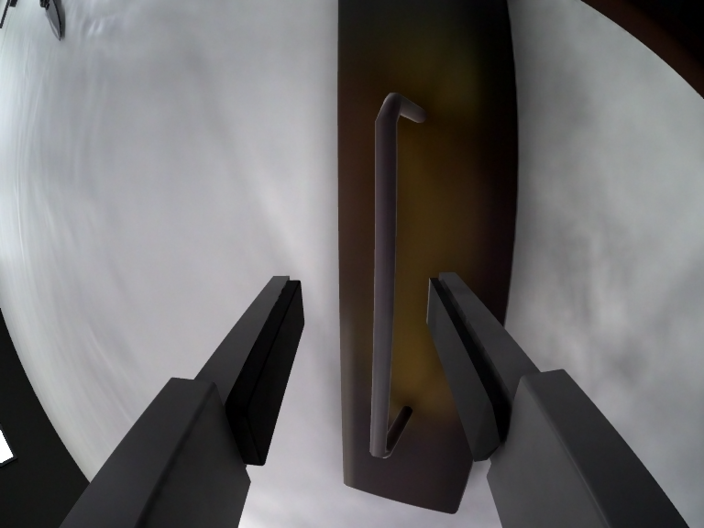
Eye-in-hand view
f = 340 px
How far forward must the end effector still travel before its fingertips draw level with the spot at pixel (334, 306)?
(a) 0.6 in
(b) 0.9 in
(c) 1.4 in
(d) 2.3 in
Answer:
d
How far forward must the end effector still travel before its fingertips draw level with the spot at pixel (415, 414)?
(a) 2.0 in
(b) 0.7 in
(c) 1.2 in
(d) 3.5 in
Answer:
b
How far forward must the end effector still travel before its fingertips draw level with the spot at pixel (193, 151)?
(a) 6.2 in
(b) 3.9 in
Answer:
b
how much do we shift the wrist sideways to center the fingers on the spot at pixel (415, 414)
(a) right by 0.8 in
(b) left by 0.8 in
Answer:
a
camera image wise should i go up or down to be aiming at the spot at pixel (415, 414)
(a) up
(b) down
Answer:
b
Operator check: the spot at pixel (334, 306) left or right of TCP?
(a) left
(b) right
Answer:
a
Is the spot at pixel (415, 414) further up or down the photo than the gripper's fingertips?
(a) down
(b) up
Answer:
a
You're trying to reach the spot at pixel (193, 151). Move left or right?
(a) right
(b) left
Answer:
b
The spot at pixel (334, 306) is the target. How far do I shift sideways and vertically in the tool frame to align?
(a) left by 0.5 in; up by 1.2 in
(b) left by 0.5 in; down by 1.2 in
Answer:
b
